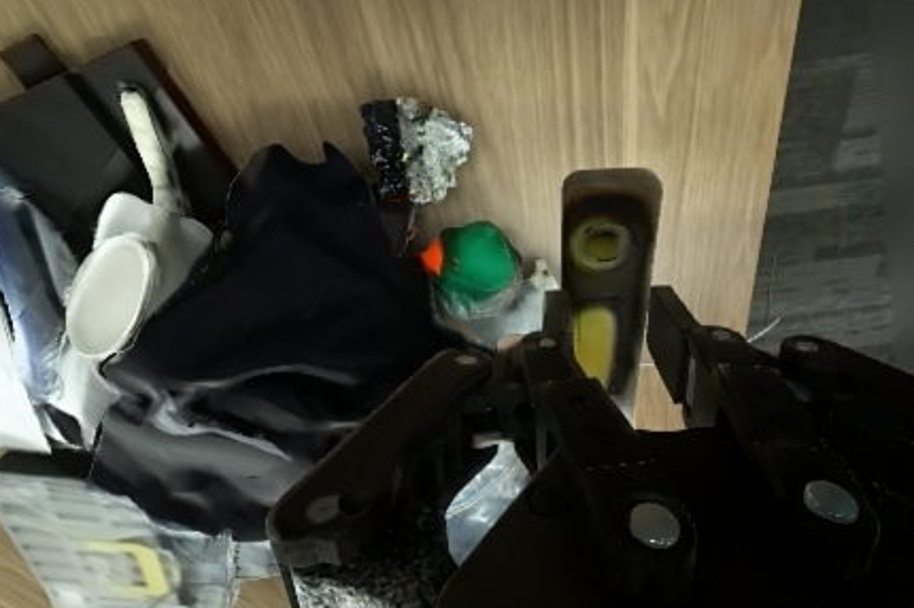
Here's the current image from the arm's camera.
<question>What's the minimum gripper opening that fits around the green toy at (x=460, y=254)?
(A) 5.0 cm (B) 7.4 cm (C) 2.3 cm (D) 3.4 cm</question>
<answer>B</answer>
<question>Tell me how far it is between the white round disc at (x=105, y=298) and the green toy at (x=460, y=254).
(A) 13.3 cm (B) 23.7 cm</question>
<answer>B</answer>
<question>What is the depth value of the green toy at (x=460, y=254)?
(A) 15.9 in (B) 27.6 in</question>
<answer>A</answer>
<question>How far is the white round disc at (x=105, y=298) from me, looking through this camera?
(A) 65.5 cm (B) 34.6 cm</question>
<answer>B</answer>
